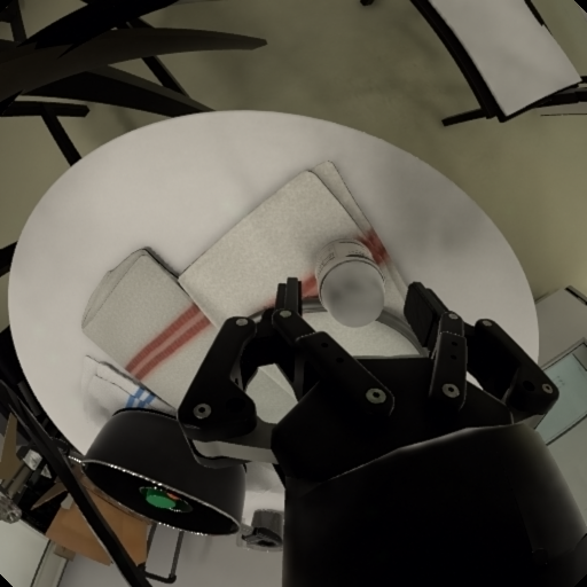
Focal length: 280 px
Any idea how far the red striped towel at pixel (140, 307) is from the chair at pixel (518, 81)?
A: 76.6 cm
B: 150.3 cm
=> A
Say the depth of the white container at pixel (337, 257).
A: 32.8 cm
B: 17.3 cm
=> B
the depth at the white towel at pixel (123, 392)?
A: 14.0 cm
B: 30.5 cm
=> B
closer one? the red striped towel at pixel (140, 307) / the chair at pixel (518, 81)
A: the red striped towel
B: the chair
=> A
